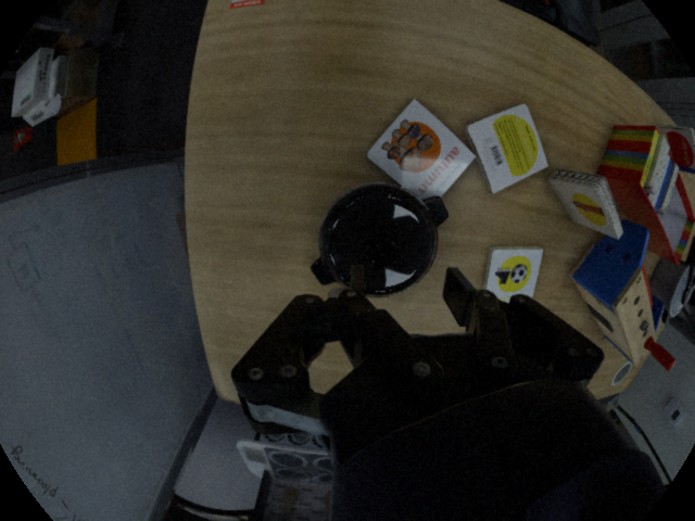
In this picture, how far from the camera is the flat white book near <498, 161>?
approx. 283 millimeters
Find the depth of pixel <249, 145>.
approx. 302 millimeters
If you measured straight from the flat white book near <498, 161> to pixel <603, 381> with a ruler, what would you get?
approx. 706 millimeters
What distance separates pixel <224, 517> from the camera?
approx. 589 millimeters
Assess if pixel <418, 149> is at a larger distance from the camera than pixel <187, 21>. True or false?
false
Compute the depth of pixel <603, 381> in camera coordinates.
approx. 450 millimeters
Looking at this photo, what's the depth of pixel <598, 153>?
approx. 270 millimeters
